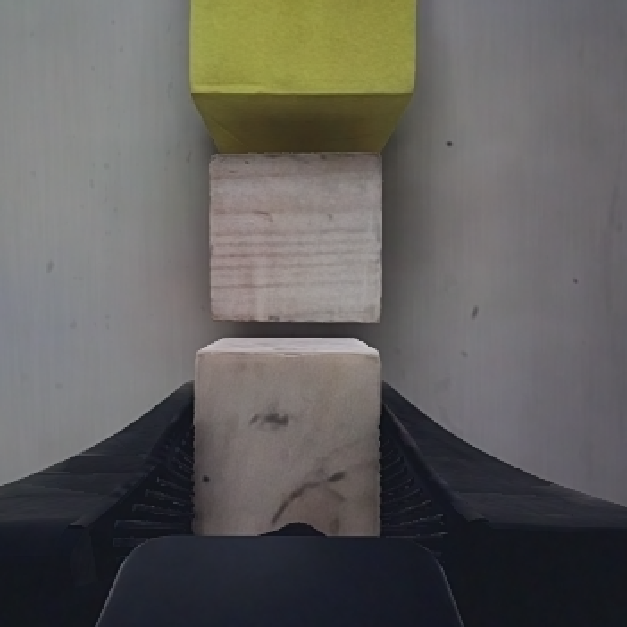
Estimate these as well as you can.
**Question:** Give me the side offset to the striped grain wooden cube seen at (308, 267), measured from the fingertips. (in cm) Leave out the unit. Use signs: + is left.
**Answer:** -0.6

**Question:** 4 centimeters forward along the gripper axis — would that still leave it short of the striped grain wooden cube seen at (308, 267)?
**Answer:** no

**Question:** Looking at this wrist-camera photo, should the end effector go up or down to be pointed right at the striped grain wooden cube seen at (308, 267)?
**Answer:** up

